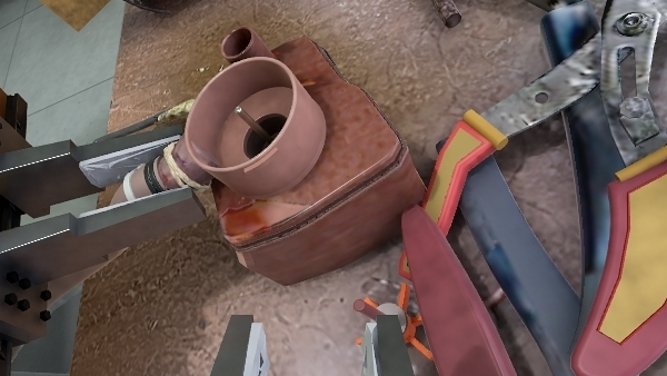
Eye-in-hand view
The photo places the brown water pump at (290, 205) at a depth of 16cm.
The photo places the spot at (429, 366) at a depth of 17cm.
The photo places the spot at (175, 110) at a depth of 27cm.
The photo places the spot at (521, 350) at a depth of 16cm.
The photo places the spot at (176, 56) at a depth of 31cm.
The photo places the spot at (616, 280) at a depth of 13cm.
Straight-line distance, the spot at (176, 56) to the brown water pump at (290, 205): 20cm.
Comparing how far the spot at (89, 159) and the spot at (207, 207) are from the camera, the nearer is the spot at (89, 159).
